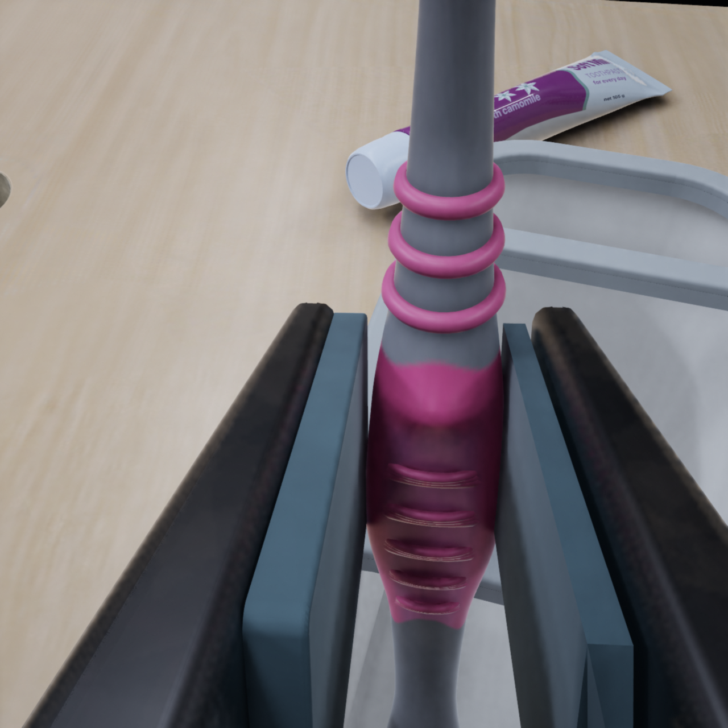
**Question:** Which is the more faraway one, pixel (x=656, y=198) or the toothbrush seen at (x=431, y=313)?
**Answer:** pixel (x=656, y=198)

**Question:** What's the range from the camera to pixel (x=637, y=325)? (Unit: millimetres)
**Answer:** 220 mm

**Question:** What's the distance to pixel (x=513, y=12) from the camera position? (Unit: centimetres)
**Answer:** 51.0 cm

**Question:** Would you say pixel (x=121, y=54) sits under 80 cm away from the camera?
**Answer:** yes

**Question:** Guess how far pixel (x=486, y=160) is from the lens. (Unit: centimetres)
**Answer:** 6.2 cm

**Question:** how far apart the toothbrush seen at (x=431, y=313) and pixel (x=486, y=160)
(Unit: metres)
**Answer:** 0.012 m

